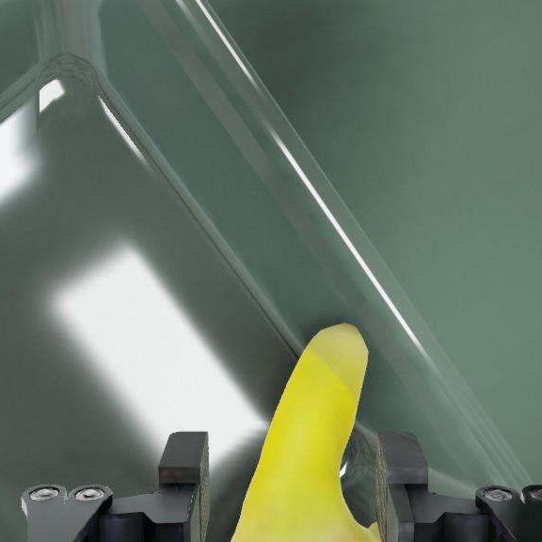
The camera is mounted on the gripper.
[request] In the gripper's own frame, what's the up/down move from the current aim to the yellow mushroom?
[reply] up by 0.5 centimetres
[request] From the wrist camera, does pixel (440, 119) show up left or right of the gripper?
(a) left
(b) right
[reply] b
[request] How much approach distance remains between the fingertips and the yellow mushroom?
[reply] 0.5 centimetres
